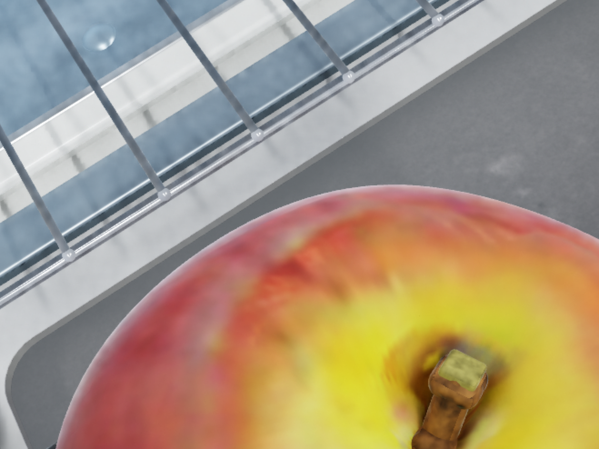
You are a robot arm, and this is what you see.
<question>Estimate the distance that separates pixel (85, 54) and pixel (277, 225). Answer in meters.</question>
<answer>approx. 0.203 m</answer>
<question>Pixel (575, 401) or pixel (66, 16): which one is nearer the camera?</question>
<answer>pixel (575, 401)</answer>
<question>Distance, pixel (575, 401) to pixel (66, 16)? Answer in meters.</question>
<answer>approx. 0.244 m</answer>
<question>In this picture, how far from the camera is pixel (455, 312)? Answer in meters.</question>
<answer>approx. 0.078 m</answer>
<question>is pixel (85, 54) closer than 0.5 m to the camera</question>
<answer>yes</answer>
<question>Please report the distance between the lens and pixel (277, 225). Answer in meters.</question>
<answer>approx. 0.084 m</answer>
